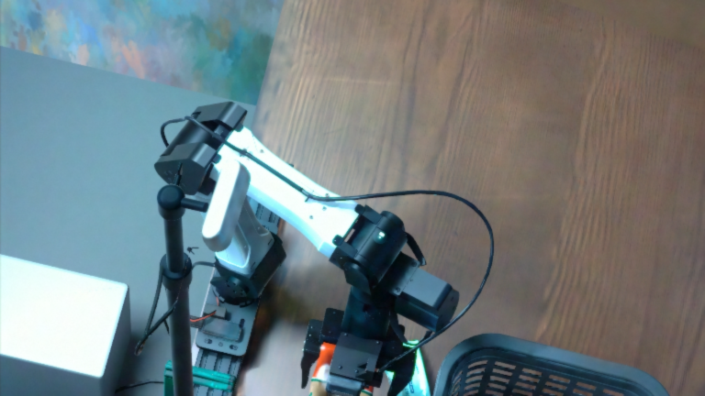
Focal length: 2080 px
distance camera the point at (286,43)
303 cm
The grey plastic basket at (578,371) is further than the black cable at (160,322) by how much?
66 cm
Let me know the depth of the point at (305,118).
299 cm
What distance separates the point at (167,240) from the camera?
205 cm
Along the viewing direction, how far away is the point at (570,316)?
290 cm
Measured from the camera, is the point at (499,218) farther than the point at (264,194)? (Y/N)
Y
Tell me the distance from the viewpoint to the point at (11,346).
334 cm
